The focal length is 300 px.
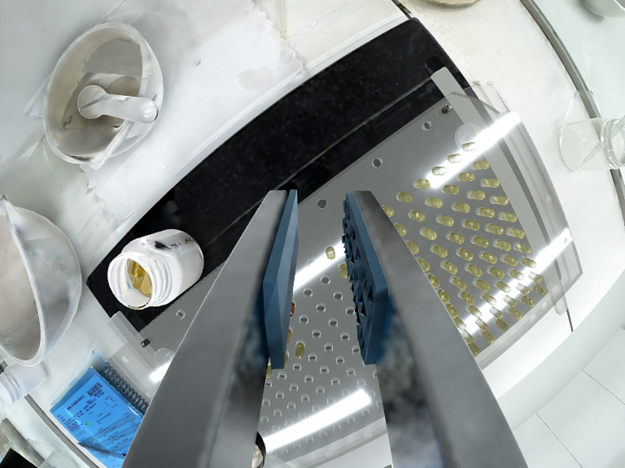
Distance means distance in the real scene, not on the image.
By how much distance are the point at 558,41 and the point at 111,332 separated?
612 millimetres

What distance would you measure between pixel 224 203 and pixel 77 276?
0.191m

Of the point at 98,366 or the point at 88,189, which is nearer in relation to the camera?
the point at 88,189

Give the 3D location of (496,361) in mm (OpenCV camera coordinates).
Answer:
(214, 148, 282)

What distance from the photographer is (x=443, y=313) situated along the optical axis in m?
0.037

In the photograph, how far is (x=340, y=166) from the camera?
22.9 cm

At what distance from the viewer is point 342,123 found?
0.223m

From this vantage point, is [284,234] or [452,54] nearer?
[284,234]

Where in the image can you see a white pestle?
[97, 100]

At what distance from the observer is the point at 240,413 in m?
0.031

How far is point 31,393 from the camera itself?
0.306 metres

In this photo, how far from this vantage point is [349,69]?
0.215m

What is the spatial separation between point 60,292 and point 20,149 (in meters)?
0.182

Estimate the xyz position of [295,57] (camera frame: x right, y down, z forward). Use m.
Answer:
(-0.015, -0.155, 0.231)

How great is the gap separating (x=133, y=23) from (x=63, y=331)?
317 millimetres

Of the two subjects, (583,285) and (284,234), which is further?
(583,285)

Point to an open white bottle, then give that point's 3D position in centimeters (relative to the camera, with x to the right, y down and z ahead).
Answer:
(168, 250), at (-9.8, 1.1, 18.9)

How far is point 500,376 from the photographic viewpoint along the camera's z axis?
11.25 inches

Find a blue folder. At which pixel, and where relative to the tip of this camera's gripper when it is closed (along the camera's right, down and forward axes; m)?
[86, 399], offset (-0.310, 0.230, 0.186)

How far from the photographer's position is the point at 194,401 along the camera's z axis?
0.025m
